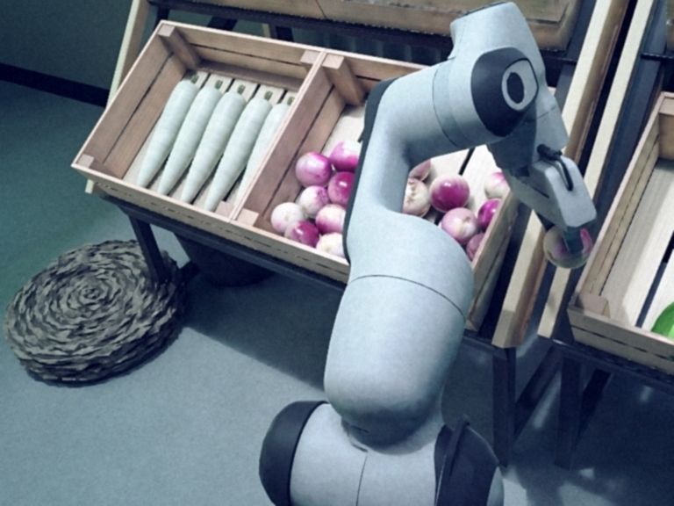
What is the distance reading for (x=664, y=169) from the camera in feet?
3.843

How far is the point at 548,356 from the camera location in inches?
59.34

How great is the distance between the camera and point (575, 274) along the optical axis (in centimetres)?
111.5

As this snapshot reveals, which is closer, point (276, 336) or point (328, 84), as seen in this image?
point (328, 84)

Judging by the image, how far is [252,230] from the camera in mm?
1244

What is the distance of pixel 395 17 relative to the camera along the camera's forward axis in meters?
1.227

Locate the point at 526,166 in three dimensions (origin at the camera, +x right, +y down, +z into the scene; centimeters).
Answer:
(21.7, -9.9, 85.0)

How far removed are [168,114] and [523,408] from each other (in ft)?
3.050

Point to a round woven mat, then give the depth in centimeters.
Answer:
[117,316], 174.1 centimeters

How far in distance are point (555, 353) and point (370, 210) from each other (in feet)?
3.055

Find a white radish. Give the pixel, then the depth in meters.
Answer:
[204, 155], 1.477 meters

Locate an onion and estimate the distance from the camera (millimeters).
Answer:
(453, 189), 1194 millimeters

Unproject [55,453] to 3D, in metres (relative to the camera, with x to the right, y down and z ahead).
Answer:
(-0.596, 0.425, 1.570)

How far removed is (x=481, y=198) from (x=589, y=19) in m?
0.320

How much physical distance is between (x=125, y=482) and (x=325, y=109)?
83.9 cm

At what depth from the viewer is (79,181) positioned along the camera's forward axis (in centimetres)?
243.7

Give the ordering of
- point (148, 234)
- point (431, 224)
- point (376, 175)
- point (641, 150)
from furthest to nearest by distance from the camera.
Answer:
point (148, 234), point (641, 150), point (376, 175), point (431, 224)

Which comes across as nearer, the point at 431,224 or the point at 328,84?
the point at 431,224

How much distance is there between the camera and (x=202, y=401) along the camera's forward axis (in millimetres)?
1628

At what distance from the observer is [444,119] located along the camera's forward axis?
2.484ft
